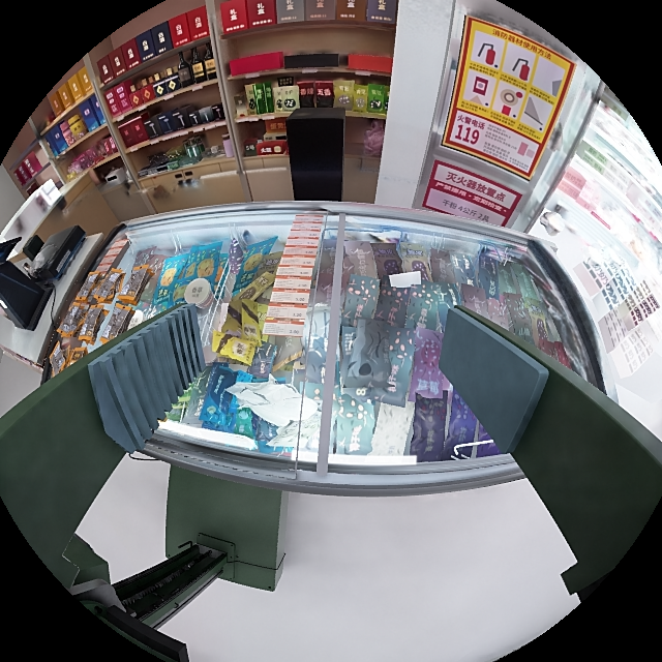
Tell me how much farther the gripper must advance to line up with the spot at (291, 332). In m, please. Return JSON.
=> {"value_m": 0.410}
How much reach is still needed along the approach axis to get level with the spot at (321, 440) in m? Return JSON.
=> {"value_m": 0.266}
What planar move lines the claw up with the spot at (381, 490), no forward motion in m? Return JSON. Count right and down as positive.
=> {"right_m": 0.098, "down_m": 0.374}
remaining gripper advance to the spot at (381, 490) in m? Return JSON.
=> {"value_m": 0.186}
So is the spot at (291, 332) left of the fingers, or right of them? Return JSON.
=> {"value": "left"}
